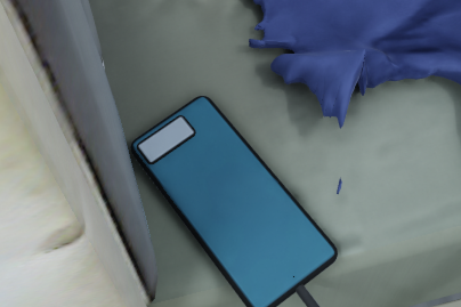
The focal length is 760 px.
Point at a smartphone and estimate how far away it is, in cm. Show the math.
Pixel: (250, 223)
Opposite edges: (170, 115), (298, 286)
Size in the image = √((298 − 170)² + (286 − 115)²) = 214 px
Real size ≈ 15.3 cm
Depth = focal length × real size / size in the image = 760 × 15.3 / 214 = 54.3 cm
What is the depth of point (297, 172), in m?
0.53
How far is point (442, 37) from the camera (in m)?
0.55
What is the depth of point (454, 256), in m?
0.55
